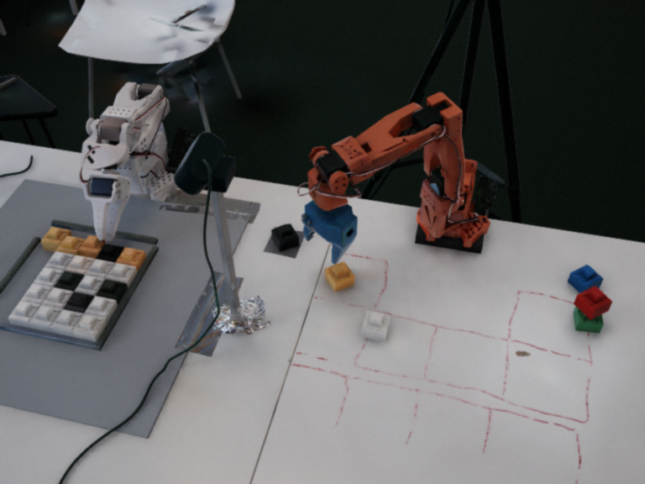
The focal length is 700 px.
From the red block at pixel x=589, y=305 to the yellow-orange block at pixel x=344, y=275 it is 32.8 cm.
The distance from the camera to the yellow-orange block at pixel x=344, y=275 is 98.6 cm.
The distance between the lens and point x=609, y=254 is 104.2 cm.
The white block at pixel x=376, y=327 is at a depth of 92.0 cm.
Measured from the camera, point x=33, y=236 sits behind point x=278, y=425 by 23.1 cm.
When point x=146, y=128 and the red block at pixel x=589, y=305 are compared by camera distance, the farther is point x=146, y=128.
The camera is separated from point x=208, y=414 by 85.5 cm.
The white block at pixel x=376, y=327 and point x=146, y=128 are 46.3 cm apart.
